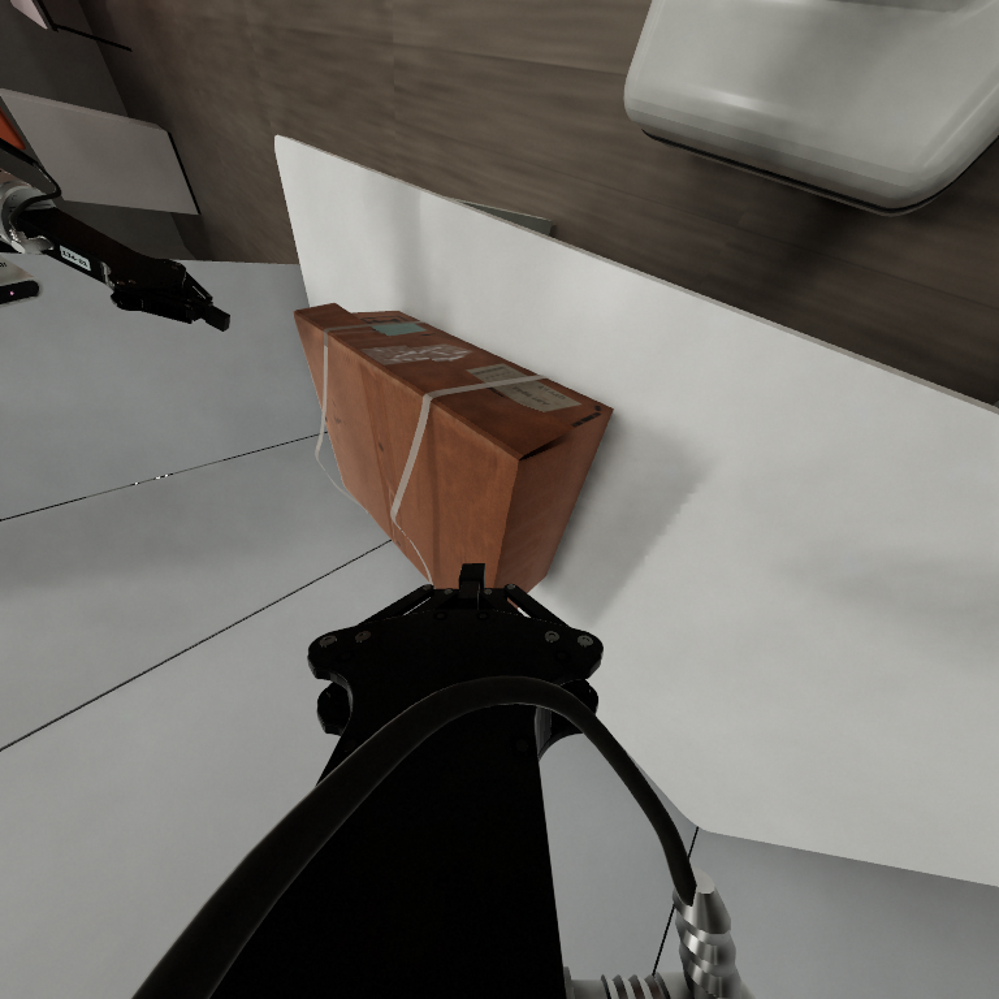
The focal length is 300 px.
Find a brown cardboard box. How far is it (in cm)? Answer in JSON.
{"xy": [441, 442], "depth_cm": 25.2}
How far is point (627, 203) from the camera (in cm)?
78.8
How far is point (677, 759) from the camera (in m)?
0.433
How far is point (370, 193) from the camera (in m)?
0.397
